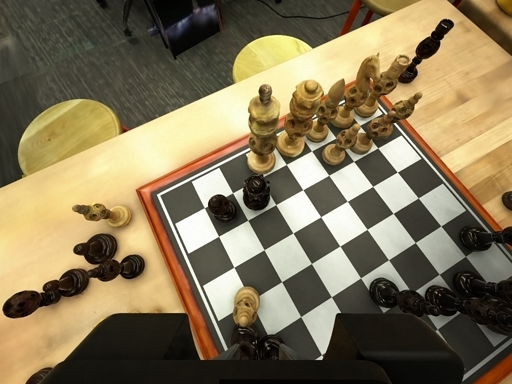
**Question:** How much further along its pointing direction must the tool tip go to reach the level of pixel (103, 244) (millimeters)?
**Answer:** 111 millimeters or so.

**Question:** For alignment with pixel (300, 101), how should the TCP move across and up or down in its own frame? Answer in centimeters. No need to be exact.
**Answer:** The in-plane displacement from the gripper axis to pixel (300, 101) amounts to 4 centimeters to the right and 17 centimeters up.

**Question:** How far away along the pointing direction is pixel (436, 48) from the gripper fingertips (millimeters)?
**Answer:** Approximately 188 millimeters.

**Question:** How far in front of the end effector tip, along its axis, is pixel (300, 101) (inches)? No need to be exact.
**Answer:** Around 3 inches to go.

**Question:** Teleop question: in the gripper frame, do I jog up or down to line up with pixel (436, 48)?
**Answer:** For pointing at pixel (436, 48), the required vertical shift in the tool frame is up.

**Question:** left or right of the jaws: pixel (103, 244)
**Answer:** Confirmed: left.

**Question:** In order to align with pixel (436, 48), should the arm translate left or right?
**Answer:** Right, no doubt.

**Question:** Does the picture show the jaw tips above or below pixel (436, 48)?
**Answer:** In the picture, the jaw tips are below pixel (436, 48).

